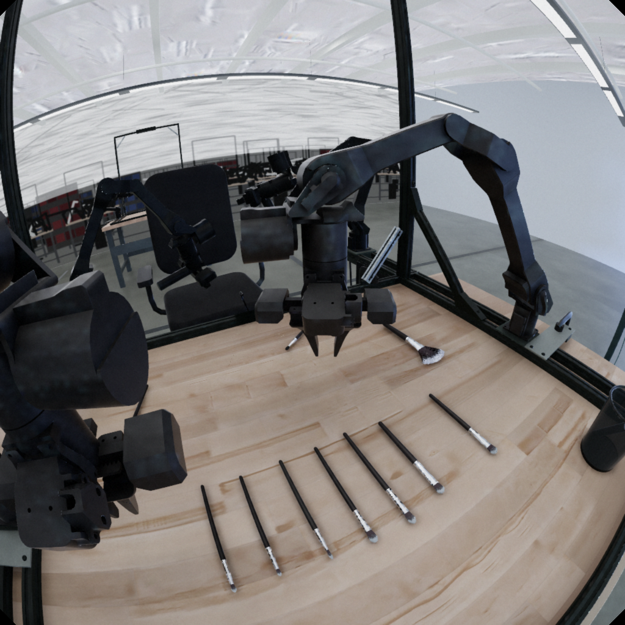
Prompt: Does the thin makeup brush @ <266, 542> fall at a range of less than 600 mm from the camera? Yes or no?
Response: yes

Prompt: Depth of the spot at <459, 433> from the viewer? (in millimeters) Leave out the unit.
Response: 355

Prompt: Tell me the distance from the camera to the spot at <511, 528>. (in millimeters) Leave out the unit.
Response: 217

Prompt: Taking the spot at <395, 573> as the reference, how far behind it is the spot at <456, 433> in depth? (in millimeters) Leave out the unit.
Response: 151

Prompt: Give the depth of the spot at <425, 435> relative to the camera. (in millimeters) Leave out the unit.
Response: 361

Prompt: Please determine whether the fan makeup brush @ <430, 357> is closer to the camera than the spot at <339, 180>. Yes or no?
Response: no

